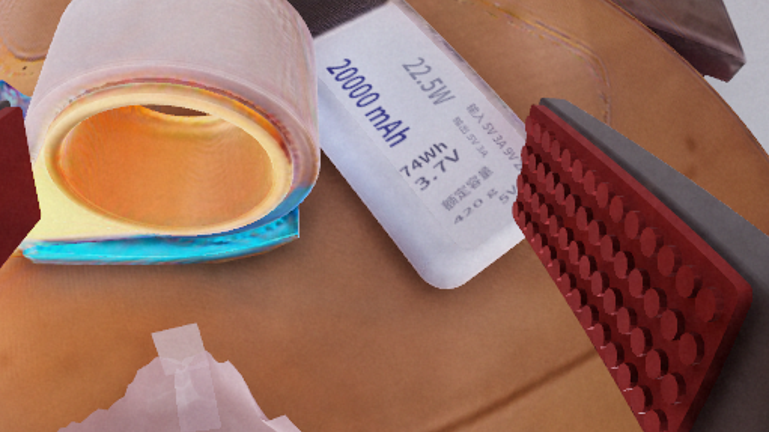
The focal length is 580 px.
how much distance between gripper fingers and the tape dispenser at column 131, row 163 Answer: 4.6 in.
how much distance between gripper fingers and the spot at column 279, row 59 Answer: 2.4 in.
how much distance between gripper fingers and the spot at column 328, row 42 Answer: 5.3 in.
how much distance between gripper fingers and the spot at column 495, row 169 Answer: 4.9 in.
